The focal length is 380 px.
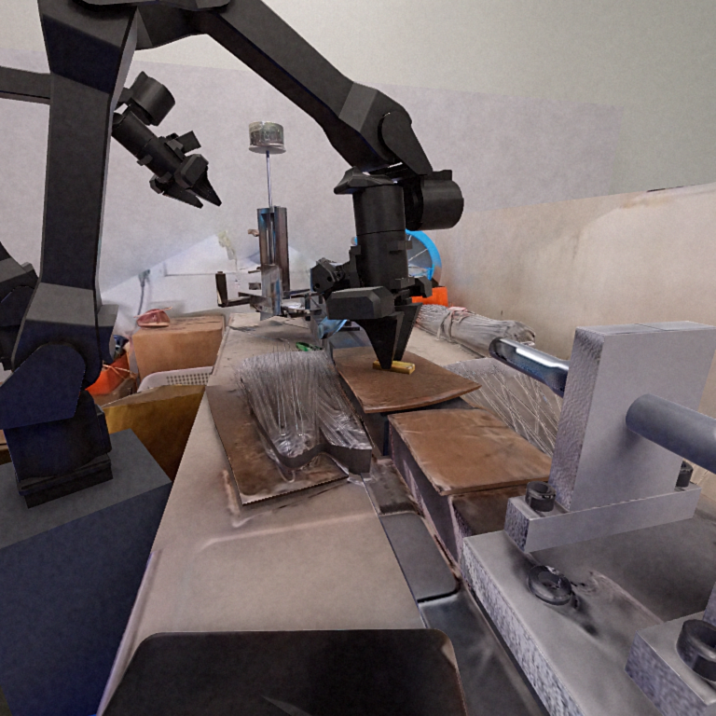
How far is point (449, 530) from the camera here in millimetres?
258

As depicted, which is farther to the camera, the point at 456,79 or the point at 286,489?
the point at 456,79

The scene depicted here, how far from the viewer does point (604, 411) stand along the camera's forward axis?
15.9 centimetres

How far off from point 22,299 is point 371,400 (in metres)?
0.617

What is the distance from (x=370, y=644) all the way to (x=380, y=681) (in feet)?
0.057

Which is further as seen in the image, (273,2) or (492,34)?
(492,34)

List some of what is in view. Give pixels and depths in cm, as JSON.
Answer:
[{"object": "brown board", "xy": [238, 417], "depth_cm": 45.5}]

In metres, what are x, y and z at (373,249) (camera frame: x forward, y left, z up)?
(0.419, -0.017, 0.119)

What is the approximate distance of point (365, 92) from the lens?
366 millimetres

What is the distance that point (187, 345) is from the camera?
3.873 feet

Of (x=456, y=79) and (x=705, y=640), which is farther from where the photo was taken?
(x=456, y=79)

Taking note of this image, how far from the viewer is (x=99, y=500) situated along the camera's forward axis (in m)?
0.326

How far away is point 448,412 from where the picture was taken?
37.0 centimetres

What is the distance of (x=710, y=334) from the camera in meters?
0.161

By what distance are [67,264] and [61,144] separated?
0.279 ft

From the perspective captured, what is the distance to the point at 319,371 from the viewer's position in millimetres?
542

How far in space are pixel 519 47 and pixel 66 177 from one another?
1766 millimetres

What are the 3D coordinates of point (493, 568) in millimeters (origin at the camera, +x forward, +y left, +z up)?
(163, -58, -89)
